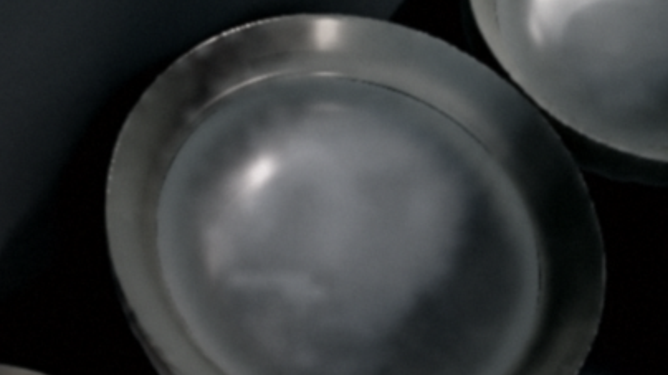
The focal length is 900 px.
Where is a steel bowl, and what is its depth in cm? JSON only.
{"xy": [409, 238], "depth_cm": 23.8}
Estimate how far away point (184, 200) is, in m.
0.217
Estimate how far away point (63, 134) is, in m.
0.201
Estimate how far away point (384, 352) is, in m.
0.220
